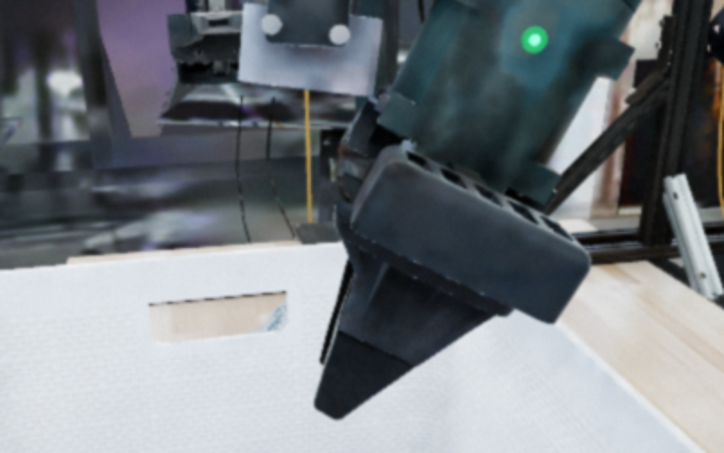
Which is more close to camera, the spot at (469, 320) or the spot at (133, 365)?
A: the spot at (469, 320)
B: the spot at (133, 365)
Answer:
A
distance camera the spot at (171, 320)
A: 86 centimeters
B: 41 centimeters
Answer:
A
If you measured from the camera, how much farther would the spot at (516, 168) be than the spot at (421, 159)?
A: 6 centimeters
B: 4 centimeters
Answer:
B
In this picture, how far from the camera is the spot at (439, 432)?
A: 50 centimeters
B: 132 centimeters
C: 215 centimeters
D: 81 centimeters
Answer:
A
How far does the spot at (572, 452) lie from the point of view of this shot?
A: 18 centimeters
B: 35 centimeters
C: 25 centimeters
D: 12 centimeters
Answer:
B
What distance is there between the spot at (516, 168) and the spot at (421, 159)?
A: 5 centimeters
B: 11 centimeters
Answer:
A
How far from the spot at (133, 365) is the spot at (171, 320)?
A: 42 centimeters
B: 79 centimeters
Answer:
A
